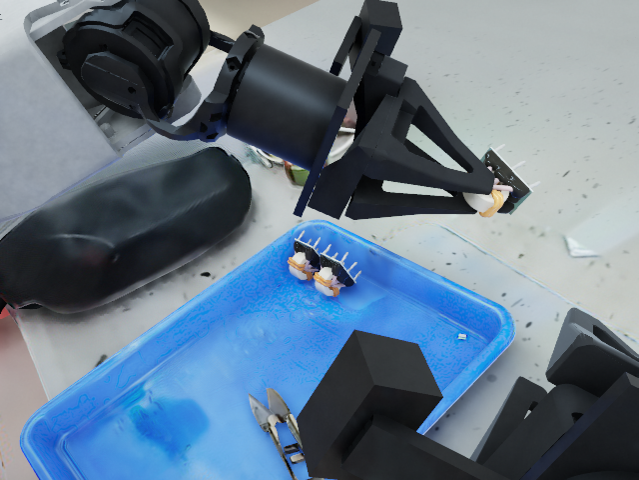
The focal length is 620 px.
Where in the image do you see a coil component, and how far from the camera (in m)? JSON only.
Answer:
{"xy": [510, 183], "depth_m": 0.365}

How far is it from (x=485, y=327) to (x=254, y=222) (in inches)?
12.01

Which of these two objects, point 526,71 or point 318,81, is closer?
point 318,81

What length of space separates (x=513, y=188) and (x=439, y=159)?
0.361 meters

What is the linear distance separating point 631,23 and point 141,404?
2.711 ft

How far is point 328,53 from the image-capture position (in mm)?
1036

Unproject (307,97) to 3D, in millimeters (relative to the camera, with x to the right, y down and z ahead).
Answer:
(-7, -78, 340)

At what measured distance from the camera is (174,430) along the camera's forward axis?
0.491 meters

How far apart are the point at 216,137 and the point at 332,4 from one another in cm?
96.3

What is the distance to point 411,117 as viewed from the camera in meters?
0.358

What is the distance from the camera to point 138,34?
332 millimetres

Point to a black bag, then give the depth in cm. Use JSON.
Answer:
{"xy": [132, 234], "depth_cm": 62.2}

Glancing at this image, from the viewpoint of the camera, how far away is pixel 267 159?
80.3 cm

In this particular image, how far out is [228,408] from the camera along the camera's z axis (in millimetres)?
497

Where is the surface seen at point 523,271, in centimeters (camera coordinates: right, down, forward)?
(18.1, 2.8, 55.1)

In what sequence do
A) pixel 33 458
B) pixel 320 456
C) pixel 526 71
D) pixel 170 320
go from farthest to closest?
pixel 526 71 → pixel 170 320 → pixel 33 458 → pixel 320 456

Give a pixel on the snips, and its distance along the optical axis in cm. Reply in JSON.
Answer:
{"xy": [277, 411], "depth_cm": 47.8}

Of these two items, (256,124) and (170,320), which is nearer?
(256,124)

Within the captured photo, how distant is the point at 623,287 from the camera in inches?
20.19

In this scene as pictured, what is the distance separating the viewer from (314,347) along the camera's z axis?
0.528 metres
